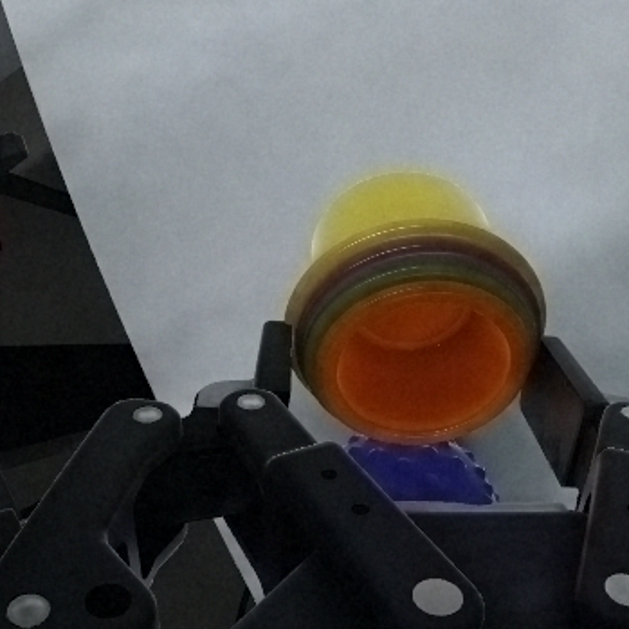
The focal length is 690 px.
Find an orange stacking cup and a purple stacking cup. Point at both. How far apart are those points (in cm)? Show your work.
Orange stacking cup: at (446, 388), depth: about 18.0 cm
Purple stacking cup: at (325, 287), depth: about 14.9 cm
Gap across the image: about 3.8 cm
Depth gap = 18.0 - 14.9 = 3.1 cm
Total distance = sqrt(gap across the image^2 + depth gap^2) = sqrt(3.8^2 + 3.1^2) = 4.9 cm
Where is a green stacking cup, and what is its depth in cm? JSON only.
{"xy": [379, 283], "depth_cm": 14.4}
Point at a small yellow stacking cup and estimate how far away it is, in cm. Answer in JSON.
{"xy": [337, 237], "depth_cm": 16.3}
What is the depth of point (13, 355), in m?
0.420
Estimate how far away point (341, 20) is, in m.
0.321
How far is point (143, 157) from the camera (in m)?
0.339
